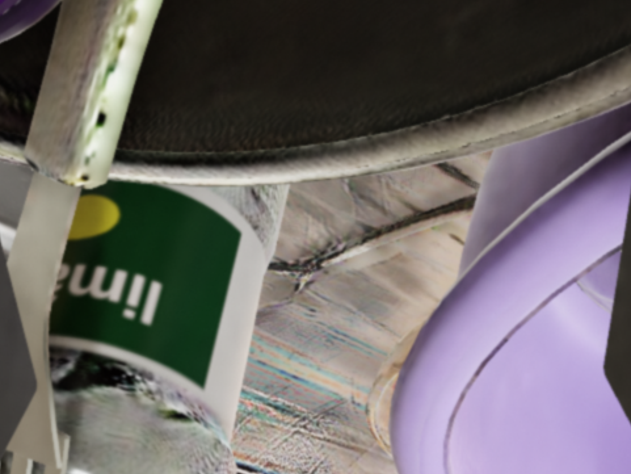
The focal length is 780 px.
### Roughly how far is the surface at x=465, y=289 from the surface at x=489, y=128 in the actual scene, in centimetres? Answer in JSON.
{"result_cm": 4.4}

### Roughly how far is the surface at x=420, y=210 from the surface at x=75, y=273 in the actual scene, in centimetres? Answer in JSON.
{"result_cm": 22.5}

### Roughly how far is the surface at x=260, y=369 from the surface at x=67, y=137 in the actual scene, in centimetres? Answer in JSON.
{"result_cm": 37.6}

### What's the depth of the surface at x=420, y=210 in this frame, in centimetres? Answer in JSON.
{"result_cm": 35.9}

### Which is the more distant of the surface at x=148, y=468 and the surface at x=260, y=369? Answer in JSON.
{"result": "surface at x=260, y=369"}

### Farther one, the surface at x=75, y=273 or the surface at x=489, y=128? Answer in JSON.
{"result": "surface at x=75, y=273"}

### Estimate the distance from the camera to the surface at x=465, y=289. Report lengths in centimetres. Answer in JSON.
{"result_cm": 13.4}

